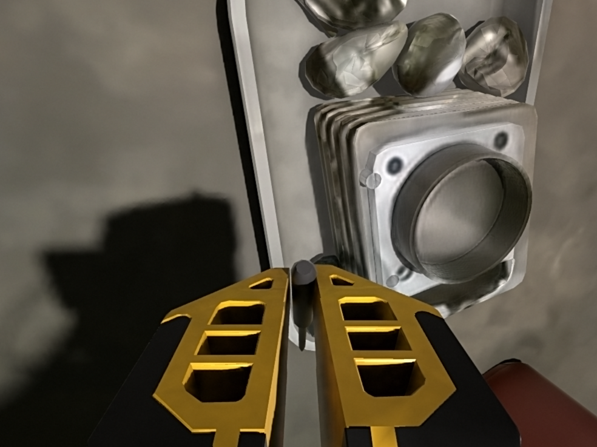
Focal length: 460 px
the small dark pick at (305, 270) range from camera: 113 mm
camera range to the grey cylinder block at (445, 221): 249 mm
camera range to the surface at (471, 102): 255 mm
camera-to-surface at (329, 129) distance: 255 mm
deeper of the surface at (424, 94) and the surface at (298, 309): the surface at (424, 94)
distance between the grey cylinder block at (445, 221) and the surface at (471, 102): 69 mm
